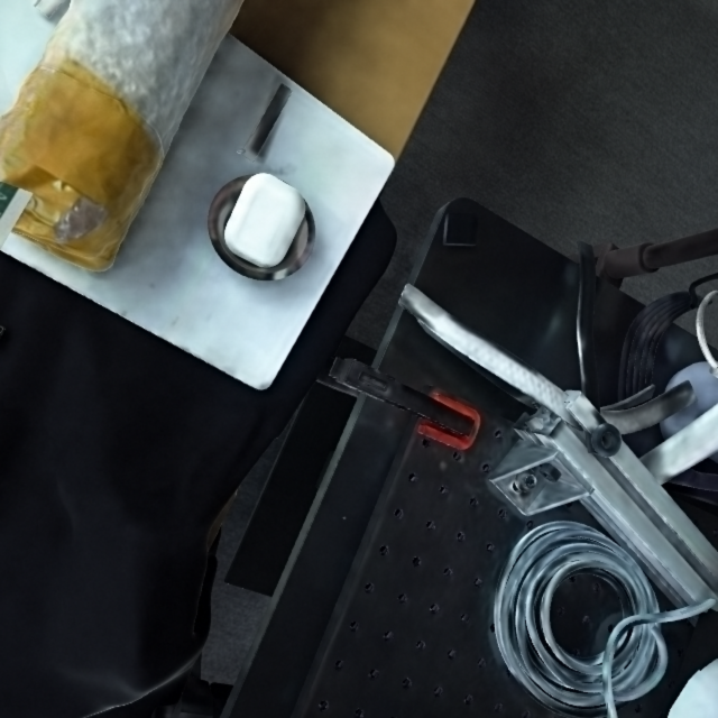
Ranking point (x=388, y=30) and point (x=226, y=592) by depth, the farther comes out as point (x=226, y=592).
Point (x=226, y=592) lies at a distance from point (x=320, y=357) of about 0.873 meters.
Point (x=129, y=716) lies at roughly 0.303 meters from the camera.
Point (x=315, y=582) lies at a distance from point (x=693, y=206) of about 1.628 meters.
From where the picture was taken, point (x=693, y=206) is about 1.409 meters away.
